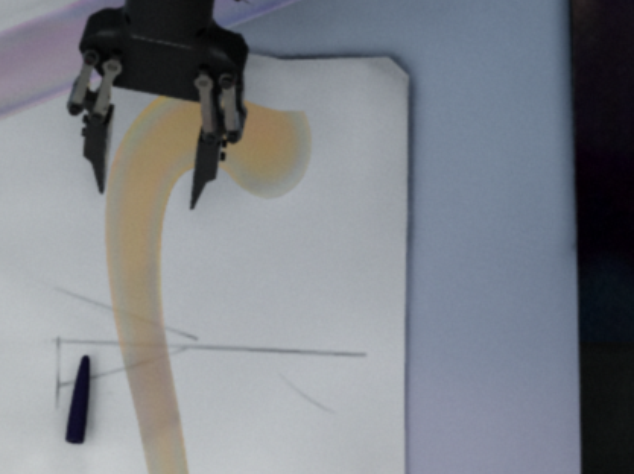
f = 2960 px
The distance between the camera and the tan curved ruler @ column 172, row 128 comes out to 6 feet.
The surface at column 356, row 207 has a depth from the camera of 6 feet.
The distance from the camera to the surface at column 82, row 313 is 6 feet.
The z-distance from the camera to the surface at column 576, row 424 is 6 feet.
